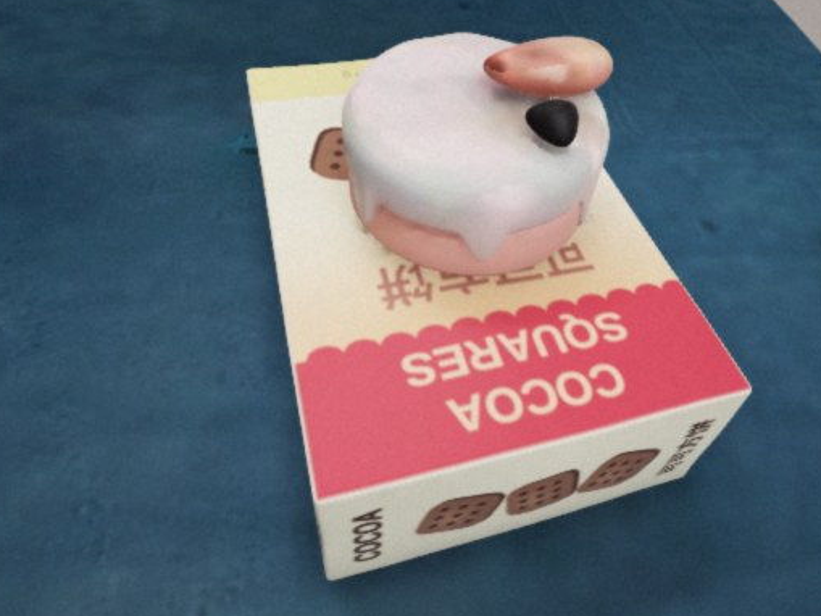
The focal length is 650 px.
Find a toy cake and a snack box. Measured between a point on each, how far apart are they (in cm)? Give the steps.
Toy cake: at (489, 162), depth ≈ 14.4 cm
Snack box: at (550, 428), depth ≈ 13.7 cm
Offset in the image plane ≈ 5.8 cm
Depth offset = 14.4 - 13.7 = 0.7 cm
Distance = √(offset in the image plane² + depth offset²) = √(5.8² + 0.7²) = 5.8 cm
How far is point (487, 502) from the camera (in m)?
0.145
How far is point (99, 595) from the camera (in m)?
0.149
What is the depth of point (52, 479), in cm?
16.6
